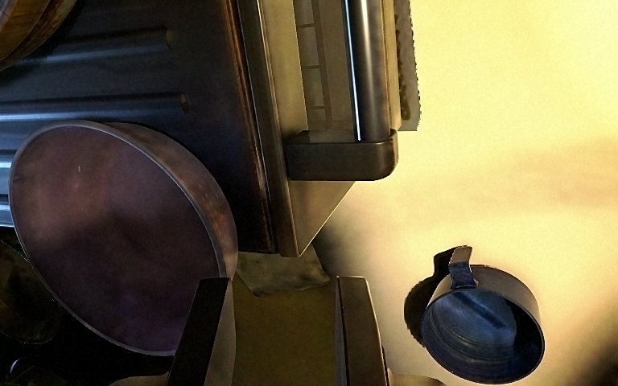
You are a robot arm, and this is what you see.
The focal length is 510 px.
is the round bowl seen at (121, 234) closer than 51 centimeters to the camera Yes
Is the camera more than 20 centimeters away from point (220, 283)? No
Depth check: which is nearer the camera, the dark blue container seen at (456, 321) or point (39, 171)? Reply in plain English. Point (39, 171), by the look of it.
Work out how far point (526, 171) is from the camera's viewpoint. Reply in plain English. 43.5 centimeters or so.
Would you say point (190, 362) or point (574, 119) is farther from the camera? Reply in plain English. Farther: point (574, 119)
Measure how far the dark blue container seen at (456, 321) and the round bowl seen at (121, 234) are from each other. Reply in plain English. They're about 36.9 centimeters apart.
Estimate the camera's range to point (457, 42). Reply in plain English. Roughly 41.3 centimeters.
